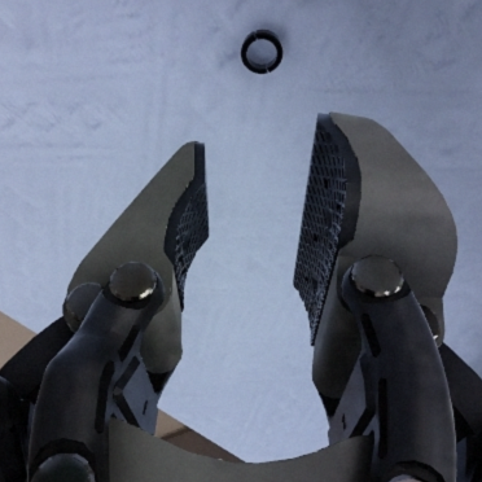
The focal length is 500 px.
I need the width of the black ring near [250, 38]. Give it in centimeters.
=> 1.3 cm
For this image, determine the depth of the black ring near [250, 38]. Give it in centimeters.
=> 15.5 cm
